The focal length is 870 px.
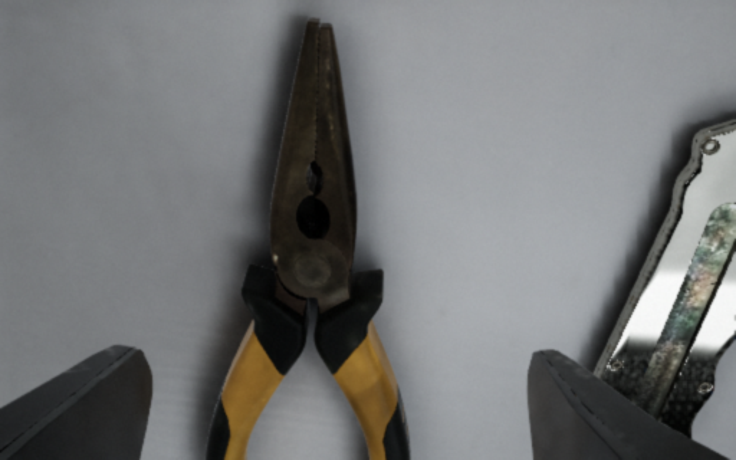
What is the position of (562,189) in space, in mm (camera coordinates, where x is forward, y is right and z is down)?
(209, 47, -10)

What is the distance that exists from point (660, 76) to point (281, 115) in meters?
0.087

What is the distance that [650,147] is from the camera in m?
0.203

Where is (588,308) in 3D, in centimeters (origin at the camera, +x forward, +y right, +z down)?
(22.5, 5.7, 2.0)

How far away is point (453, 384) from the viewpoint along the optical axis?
9.38 inches

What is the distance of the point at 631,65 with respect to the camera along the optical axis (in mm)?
194

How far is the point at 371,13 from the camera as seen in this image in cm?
19.0

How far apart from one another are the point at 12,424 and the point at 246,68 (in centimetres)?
10.9

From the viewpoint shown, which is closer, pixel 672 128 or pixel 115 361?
pixel 115 361

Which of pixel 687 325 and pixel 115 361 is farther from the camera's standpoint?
pixel 687 325

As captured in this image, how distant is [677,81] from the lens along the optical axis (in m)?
0.196

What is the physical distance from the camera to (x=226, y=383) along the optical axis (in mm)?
225

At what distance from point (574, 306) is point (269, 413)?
0.293 feet

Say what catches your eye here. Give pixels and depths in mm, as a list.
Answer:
- pliers (269, 352): 216 mm

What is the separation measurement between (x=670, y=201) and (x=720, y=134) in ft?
0.076

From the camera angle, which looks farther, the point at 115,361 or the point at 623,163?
the point at 623,163

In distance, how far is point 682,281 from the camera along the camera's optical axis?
211mm

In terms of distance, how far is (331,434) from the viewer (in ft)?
0.813
